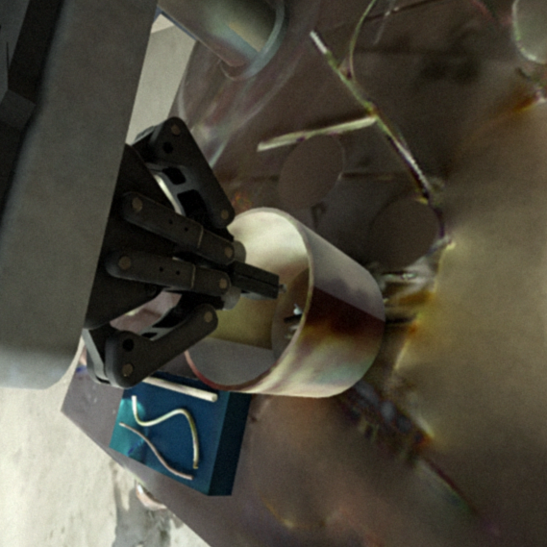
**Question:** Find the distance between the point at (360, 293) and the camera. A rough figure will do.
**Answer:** about 0.29 m

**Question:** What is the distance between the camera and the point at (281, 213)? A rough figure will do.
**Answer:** about 0.28 m

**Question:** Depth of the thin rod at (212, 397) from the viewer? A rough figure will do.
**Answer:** about 0.36 m

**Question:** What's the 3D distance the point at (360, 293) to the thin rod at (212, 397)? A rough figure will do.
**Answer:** about 0.14 m

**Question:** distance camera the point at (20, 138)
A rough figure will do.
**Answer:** about 0.11 m

